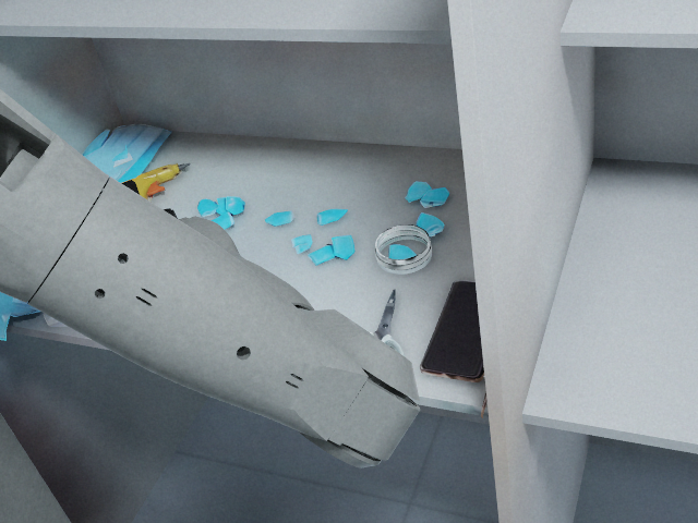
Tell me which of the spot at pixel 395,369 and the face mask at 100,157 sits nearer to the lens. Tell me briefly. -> The spot at pixel 395,369 is in front.
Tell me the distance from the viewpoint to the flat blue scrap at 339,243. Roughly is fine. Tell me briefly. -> Looks like 52 inches.
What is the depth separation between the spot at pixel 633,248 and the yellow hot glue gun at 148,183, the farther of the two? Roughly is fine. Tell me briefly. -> My estimate is 12 inches.
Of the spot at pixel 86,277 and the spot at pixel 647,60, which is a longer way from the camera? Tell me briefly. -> The farther one is the spot at pixel 647,60.
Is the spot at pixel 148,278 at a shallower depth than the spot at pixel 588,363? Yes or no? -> yes
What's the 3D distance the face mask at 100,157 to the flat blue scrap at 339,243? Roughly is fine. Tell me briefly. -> Just about 22 inches.
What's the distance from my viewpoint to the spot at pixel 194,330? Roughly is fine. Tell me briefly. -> It's 25 inches away.
